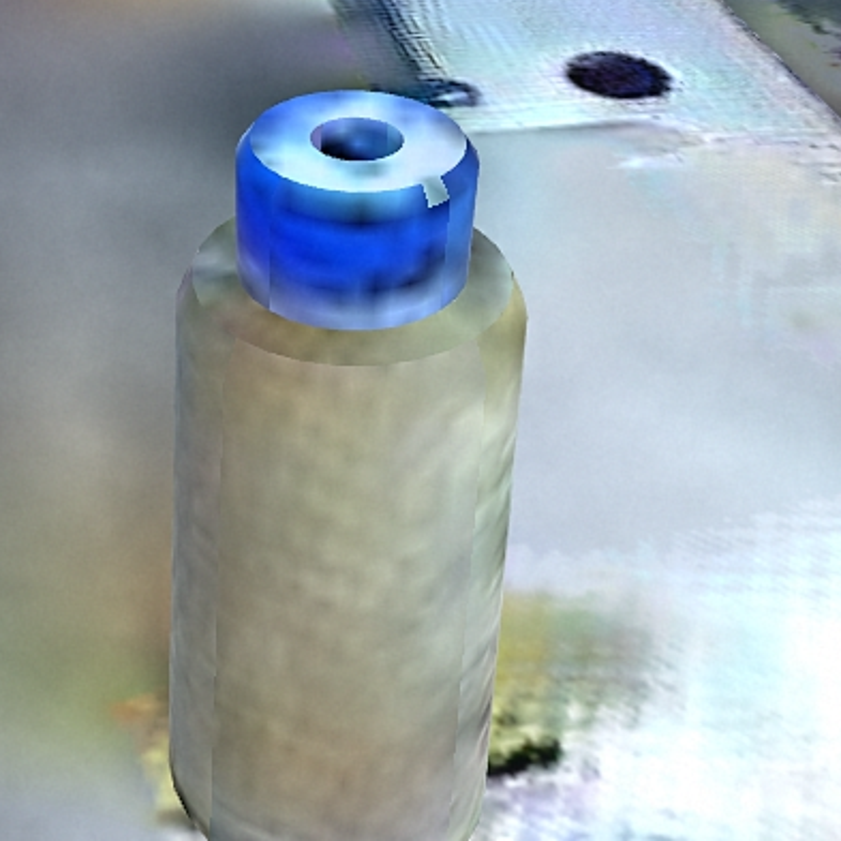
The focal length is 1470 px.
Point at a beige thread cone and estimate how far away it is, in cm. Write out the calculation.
Location: (362, 501)
Edges: (173, 462), (513, 470)
Apparent size = sqrt((513 - 173)**2 + (470 - 462)**2) = 340 px
Real size ~ 4.9 cm
Depth = focal length * real size / apparent size = 1470 * 4.9 / 340 = 21.2 cm
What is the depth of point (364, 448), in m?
0.190
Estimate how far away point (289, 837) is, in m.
0.230
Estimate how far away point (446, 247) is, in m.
0.187
